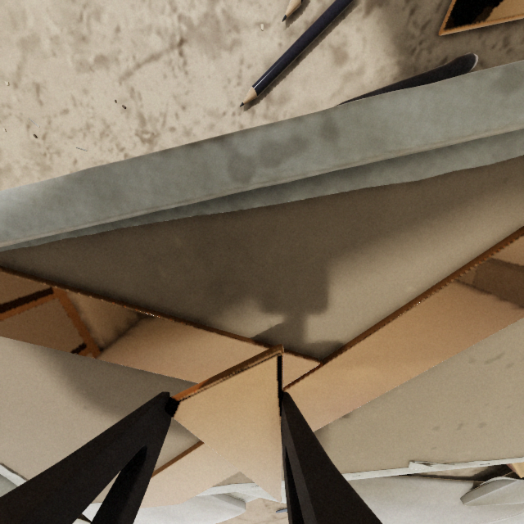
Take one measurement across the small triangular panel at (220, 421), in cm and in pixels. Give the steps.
Real span ≈ 4.1 cm
Opposite edges: (178, 421), (280, 423)
Span in pixels = √((280 - 178)² + (423 - 421)²) = 102 px
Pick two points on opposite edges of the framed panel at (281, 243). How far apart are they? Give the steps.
Real span ≈ 15.0 cm
Opposite edges: (252, 126), (310, 356)
Span in pixels = √((310 - 252)² + (356 - 126)²) = 237 px
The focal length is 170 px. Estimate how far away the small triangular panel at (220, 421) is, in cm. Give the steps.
Distance from the camera = focal length · real span / span in pixels = 170 · 4.1 / 102 = 6.8 cm
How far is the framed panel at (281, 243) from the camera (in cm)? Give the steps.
Distance from the camera = focal length · real span / span in pixels = 170 · 15.0 / 237 = 10.8 cm
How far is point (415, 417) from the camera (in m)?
0.163
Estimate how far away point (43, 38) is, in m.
0.126
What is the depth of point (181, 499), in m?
0.207
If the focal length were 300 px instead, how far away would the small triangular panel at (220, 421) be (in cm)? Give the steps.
Distance from the camera = focal length · real span / span in pixels = 300 · 4.1 / 102 = 12.1 cm
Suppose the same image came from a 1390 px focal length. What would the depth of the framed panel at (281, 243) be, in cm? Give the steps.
Distance from the camera = focal length · real span / span in pixels = 1390 · 15.0 / 237 = 88.0 cm
